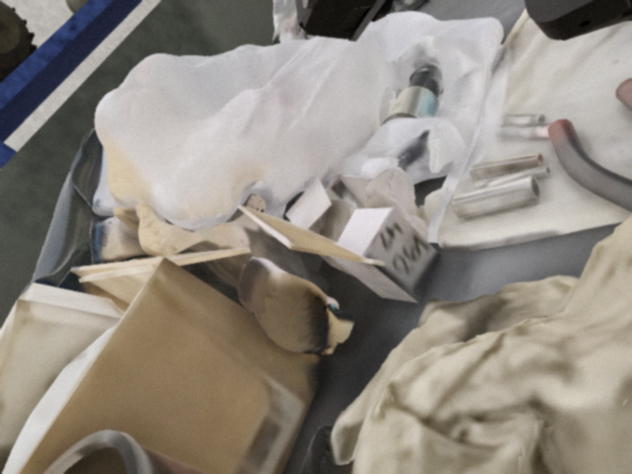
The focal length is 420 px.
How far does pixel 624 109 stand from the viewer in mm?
237

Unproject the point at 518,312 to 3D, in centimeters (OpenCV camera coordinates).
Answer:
(9.0, 3.3, 18.6)

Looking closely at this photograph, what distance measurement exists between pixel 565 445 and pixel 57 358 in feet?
0.778

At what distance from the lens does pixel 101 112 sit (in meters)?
0.266

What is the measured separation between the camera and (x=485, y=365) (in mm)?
148

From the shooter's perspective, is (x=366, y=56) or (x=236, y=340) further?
(x=366, y=56)

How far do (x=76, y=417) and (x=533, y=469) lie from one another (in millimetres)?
179

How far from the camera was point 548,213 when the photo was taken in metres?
0.230

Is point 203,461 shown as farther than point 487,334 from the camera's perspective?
Yes

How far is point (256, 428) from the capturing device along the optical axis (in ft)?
0.795

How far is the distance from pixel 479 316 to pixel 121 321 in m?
0.165

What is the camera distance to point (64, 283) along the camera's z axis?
1.305 feet

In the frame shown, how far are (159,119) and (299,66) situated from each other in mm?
114

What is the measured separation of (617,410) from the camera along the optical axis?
0.408 feet

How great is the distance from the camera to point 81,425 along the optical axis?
0.606 ft

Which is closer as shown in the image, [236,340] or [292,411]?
[236,340]

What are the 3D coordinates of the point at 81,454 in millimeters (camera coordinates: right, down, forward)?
(-88, 82, 159)

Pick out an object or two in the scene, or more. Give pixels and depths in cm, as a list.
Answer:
- small open cardboard box (307, 239): 23.0 cm
